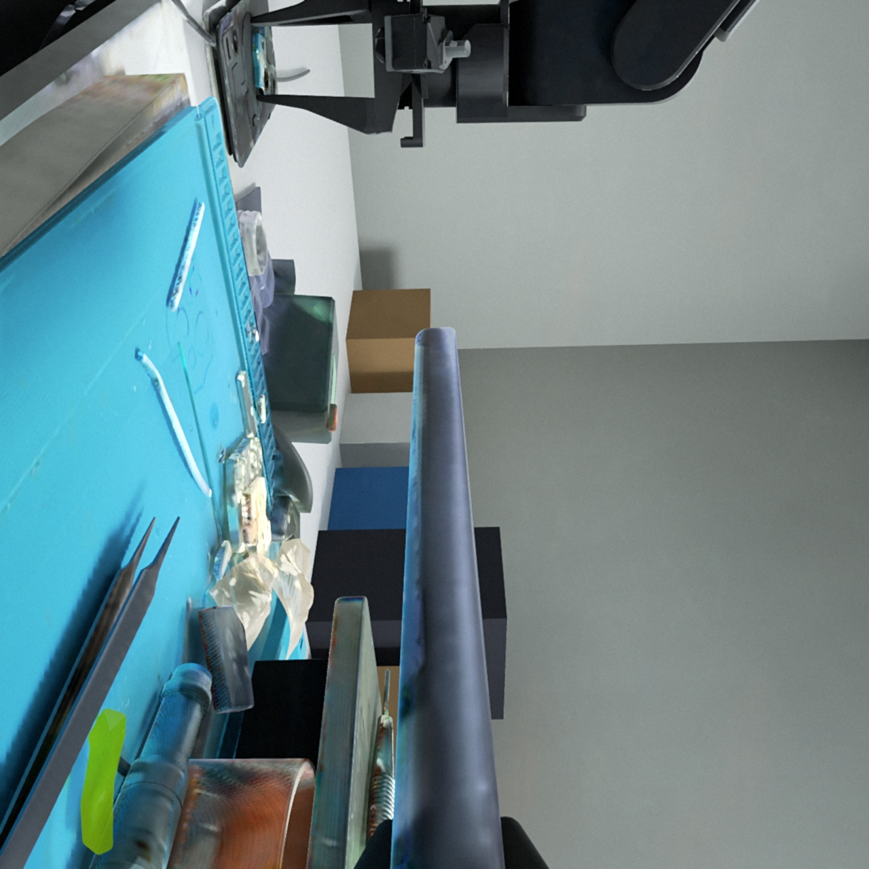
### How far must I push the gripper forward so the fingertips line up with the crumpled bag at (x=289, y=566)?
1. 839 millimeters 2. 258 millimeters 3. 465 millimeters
2

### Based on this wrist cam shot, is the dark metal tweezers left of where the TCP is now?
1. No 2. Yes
2

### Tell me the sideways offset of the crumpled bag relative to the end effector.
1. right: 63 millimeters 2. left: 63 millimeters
2

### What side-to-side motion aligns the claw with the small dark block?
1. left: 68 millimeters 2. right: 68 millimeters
1

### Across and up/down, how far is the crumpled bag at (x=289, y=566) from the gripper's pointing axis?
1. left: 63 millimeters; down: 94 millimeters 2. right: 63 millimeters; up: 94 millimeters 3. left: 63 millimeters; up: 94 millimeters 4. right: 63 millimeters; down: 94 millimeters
1

